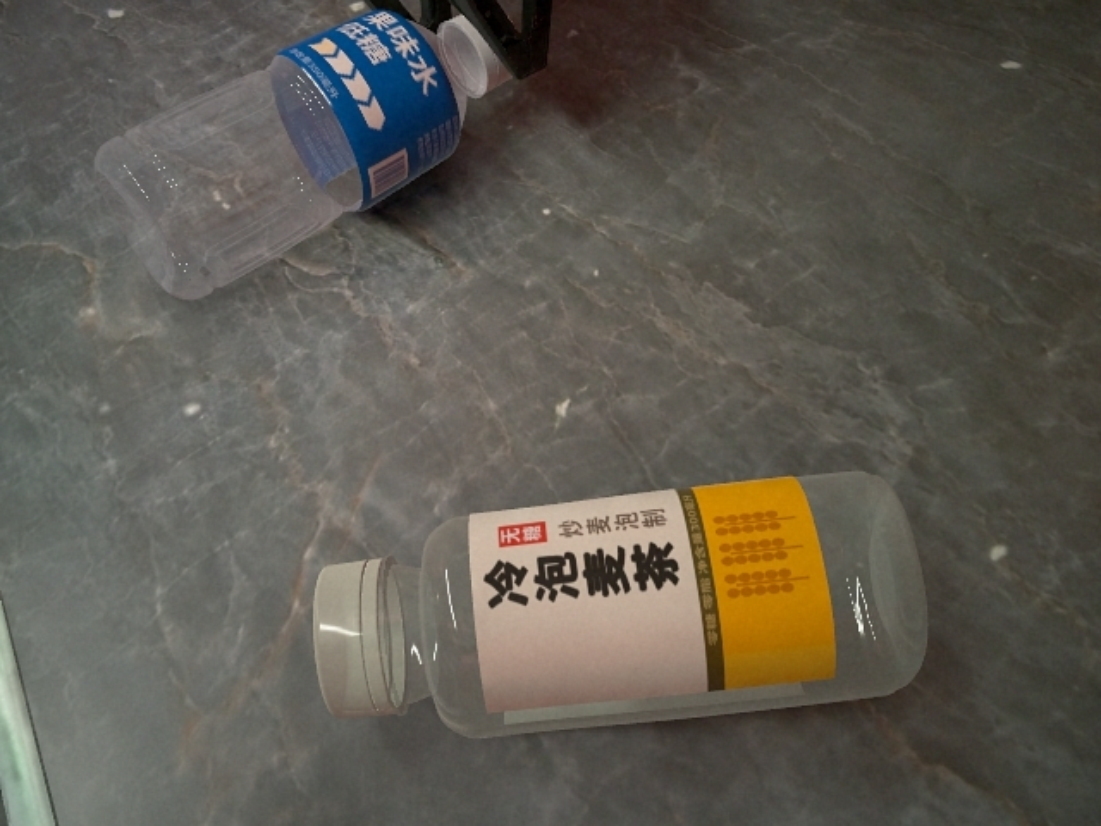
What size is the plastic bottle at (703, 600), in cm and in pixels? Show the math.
Real span ≈ 13.0 cm
Edge pixels: (380, 637), (921, 576)
Span in the image = sqrt((921 - 380)^2 + (637 - 576)^2) = 544 px
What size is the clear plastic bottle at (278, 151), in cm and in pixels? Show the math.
Real span ≈ 14.6 cm
Edge pixels: (125, 235), (474, 45)
Span in the image = sqrt((474 - 125)^2 + (235 - 45)^2) = 397 px
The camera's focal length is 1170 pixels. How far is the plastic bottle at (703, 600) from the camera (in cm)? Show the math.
Depth = focal length * real span / span in the image = 1170 * 13.0 / 544 = 28.0 cm
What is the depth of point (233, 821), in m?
0.306
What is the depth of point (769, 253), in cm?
41.8
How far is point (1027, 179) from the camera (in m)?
0.431
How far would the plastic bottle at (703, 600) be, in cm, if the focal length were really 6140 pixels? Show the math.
Depth = focal length * real span / span in the image = 6140 * 13.0 / 544 = 146.7 cm
